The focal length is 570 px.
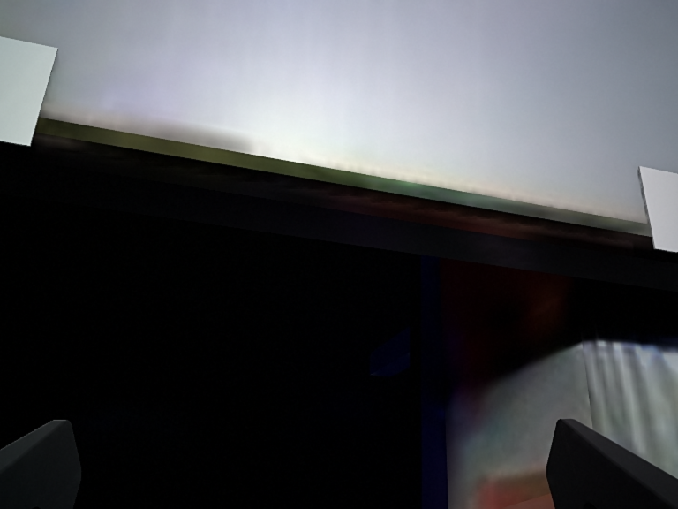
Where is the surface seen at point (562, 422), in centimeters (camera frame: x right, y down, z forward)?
(4.1, 3.1, 10.4)

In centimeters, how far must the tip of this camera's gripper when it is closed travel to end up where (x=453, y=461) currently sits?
44.8

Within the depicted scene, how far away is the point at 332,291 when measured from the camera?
1079 millimetres

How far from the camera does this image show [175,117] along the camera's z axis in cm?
28.5

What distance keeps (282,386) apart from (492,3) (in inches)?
29.59

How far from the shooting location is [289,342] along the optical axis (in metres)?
1.02

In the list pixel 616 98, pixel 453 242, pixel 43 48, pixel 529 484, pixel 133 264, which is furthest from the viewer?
pixel 133 264

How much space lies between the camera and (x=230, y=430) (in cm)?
93.9

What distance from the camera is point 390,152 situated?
12.29 inches

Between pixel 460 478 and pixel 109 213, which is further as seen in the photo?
pixel 109 213

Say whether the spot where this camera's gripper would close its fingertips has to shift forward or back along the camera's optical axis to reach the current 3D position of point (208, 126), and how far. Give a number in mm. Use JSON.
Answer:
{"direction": "forward", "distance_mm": 180}

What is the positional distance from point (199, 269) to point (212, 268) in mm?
23

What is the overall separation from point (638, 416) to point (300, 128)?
0.30 metres

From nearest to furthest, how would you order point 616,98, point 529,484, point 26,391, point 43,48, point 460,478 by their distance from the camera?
point 43,48 < point 616,98 < point 529,484 < point 460,478 < point 26,391

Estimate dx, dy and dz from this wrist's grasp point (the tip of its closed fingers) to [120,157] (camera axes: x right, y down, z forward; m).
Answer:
(-0.104, -0.084, 0.176)

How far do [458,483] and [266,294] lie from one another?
0.60 meters

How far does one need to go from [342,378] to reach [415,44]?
29.94 inches

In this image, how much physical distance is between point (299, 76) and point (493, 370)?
0.31 meters

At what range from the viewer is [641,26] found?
0.41 metres

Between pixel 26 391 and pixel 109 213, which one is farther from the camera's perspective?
pixel 109 213

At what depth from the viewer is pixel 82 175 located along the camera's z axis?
0.925 ft

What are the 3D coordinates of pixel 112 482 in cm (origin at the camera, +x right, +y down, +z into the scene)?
(-34.3, 34.4, 86.7)

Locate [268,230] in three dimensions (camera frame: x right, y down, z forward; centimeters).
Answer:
(-4.1, -1.4, 33.3)

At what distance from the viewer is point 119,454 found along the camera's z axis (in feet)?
2.90

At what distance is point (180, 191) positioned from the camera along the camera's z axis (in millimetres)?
293

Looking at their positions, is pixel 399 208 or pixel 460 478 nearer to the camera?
pixel 399 208

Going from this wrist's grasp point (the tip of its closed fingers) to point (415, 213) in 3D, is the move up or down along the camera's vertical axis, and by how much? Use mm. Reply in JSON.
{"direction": "up", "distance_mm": 59}
